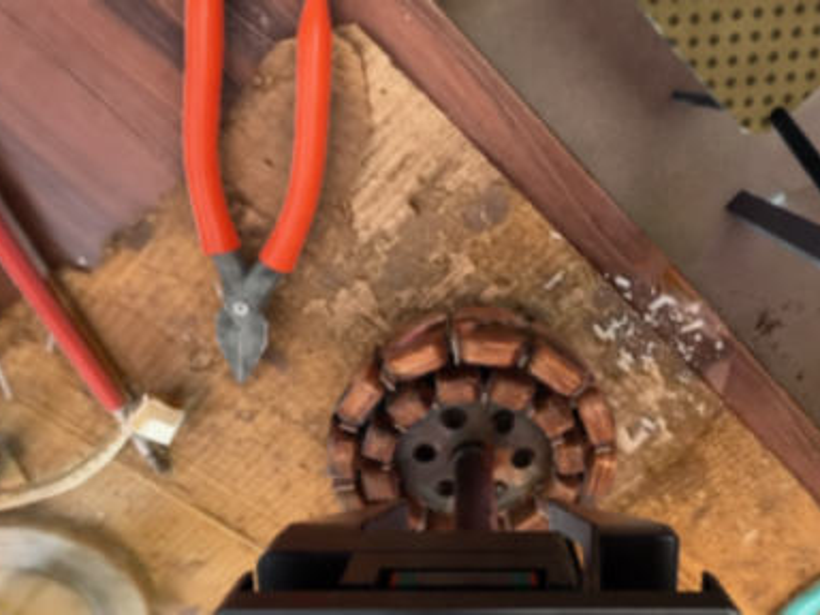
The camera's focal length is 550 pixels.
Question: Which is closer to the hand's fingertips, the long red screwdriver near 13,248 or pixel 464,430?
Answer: Pixel 464,430.

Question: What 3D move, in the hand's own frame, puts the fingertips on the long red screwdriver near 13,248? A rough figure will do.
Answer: 20 cm to the left; 10 cm up; 4 cm forward.

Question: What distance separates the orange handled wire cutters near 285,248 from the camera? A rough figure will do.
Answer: Around 24 cm.

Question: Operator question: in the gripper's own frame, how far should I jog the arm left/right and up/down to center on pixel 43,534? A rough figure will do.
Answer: 24 cm to the left; 6 cm down.

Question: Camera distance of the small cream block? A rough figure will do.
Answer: Around 27 cm.

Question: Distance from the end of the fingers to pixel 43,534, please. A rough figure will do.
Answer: Around 27 cm.

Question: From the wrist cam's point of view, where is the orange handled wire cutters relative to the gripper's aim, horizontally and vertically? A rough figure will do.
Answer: 8 cm to the left; 10 cm up.

